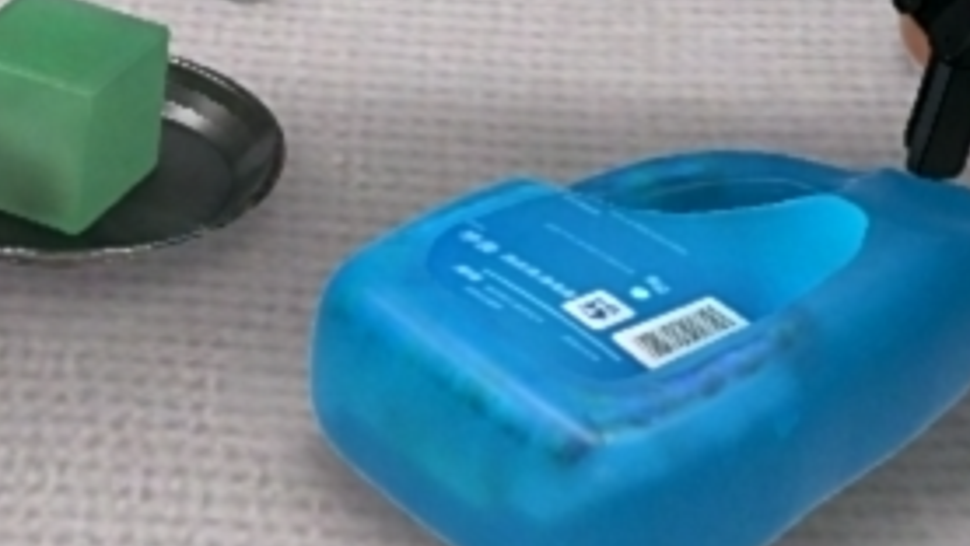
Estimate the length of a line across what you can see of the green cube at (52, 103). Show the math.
Real size ~ 7.3 cm
Edges: (18, 216), (84, 0)
Size in pixels = sqrt((84 - 18)**2 + (216 - 0)**2) = 226 px
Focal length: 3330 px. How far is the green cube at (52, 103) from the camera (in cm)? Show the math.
Depth = focal length * real size / size in pixels = 3330 * 7.3 / 226 = 107.6 cm
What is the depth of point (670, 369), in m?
0.871
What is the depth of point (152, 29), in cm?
104.0
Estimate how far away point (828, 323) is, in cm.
89.8
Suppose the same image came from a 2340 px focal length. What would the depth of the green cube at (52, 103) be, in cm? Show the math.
Depth = focal length * real size / size in pixels = 2340 * 7.3 / 226 = 75.6 cm
